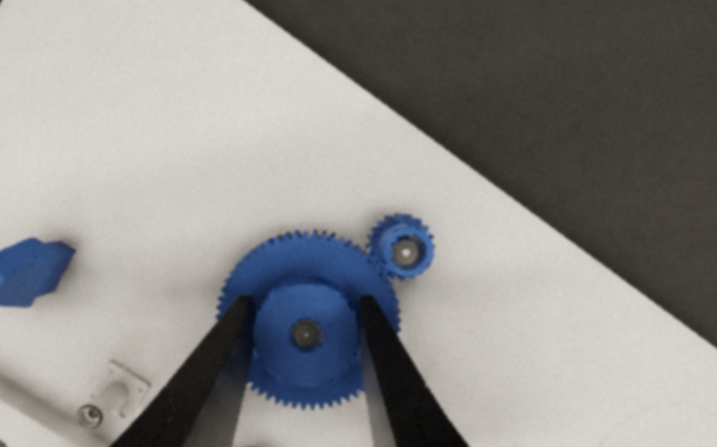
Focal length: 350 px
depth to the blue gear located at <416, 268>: 106 millimeters
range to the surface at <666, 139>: 138 millimeters
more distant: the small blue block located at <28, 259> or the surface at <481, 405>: the surface at <481, 405>
